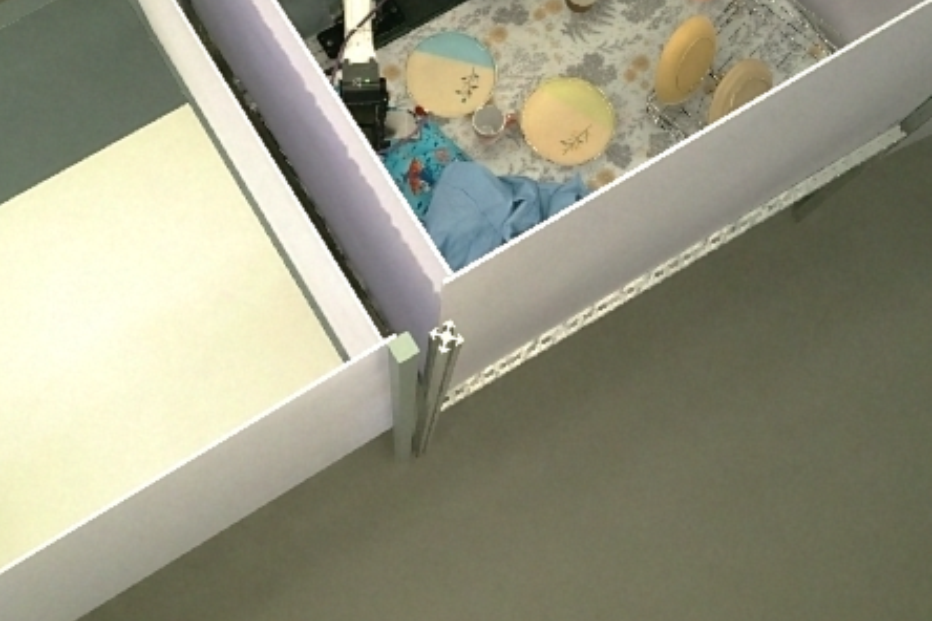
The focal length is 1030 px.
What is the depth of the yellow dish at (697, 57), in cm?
211.4
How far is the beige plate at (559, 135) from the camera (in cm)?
225.5
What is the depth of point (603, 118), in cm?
226.8
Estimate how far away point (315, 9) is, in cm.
236.0
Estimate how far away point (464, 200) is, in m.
2.139
